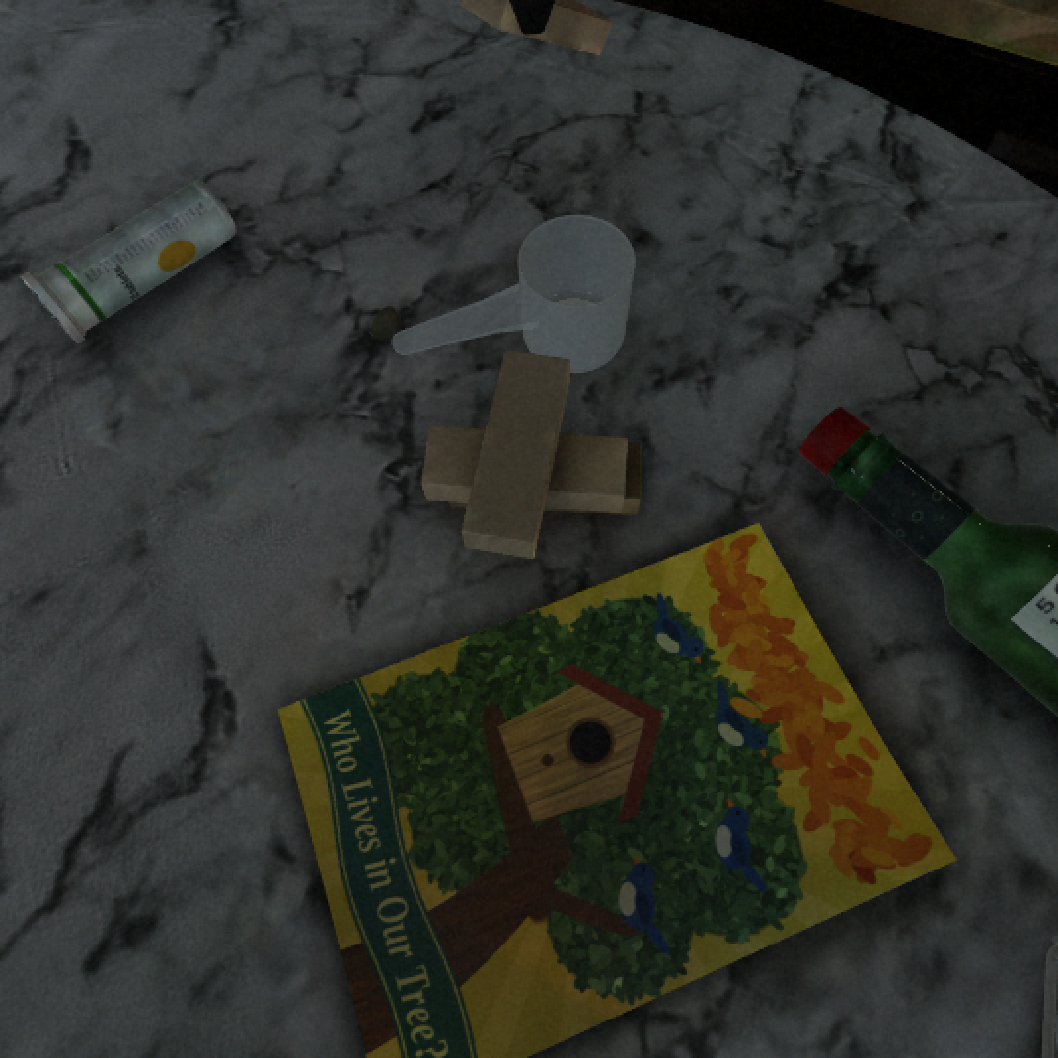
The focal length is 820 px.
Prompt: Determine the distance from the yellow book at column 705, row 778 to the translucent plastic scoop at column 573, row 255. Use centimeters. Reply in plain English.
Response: The distance is about 21.6 cm.

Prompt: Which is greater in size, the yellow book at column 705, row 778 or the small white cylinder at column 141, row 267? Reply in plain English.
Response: The yellow book wins.

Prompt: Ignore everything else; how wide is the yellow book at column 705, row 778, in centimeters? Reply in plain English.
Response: Approximately 12.9 cm.

